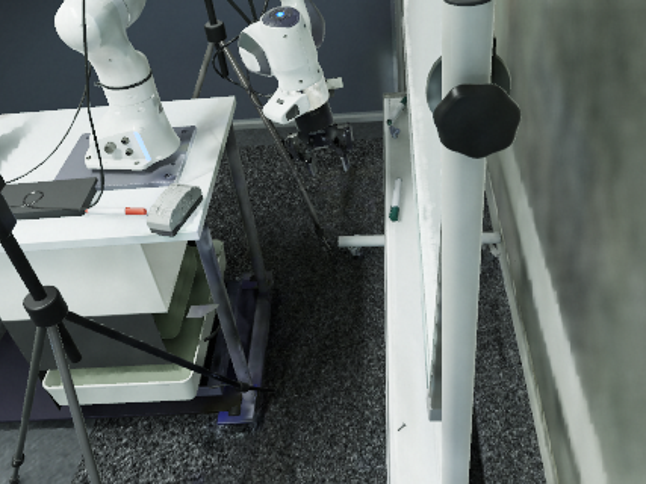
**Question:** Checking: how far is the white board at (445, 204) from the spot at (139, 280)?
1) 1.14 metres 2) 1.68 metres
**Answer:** 1)

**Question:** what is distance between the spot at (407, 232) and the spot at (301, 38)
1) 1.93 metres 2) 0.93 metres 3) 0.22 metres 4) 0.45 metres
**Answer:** 4)

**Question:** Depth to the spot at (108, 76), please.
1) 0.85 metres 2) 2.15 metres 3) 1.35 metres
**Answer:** 3)

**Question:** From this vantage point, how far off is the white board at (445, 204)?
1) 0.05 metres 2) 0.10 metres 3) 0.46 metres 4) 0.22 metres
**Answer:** 3)

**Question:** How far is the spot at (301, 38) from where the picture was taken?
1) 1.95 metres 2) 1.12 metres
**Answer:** 2)

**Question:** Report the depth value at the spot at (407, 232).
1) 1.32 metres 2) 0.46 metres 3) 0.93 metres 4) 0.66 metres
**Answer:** 1)

